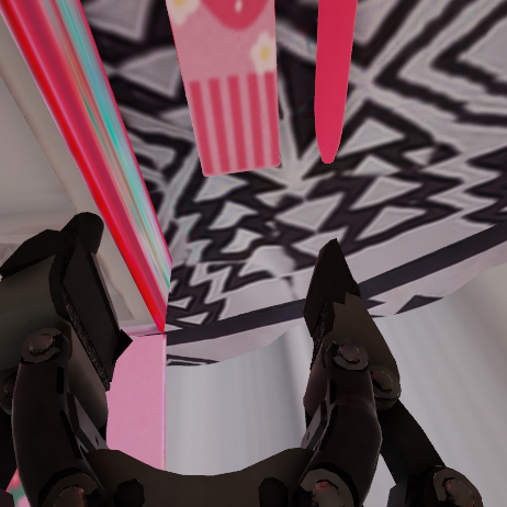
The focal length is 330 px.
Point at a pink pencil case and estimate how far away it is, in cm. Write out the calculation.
Position in the image: (236, 121)
Endpoints: (182, 78), (277, 75)
Apparent size = √((277 - 182)² + (78 - 75)²) = 95 px
Real size ≈ 4.2 cm
Distance = focal length × real size / apparent size = 330 × 4.2 / 95 = 14.6 cm
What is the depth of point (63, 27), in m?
0.12
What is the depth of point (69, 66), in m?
0.12
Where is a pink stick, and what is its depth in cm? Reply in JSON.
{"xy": [326, 115], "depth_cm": 16.1}
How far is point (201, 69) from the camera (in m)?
0.14
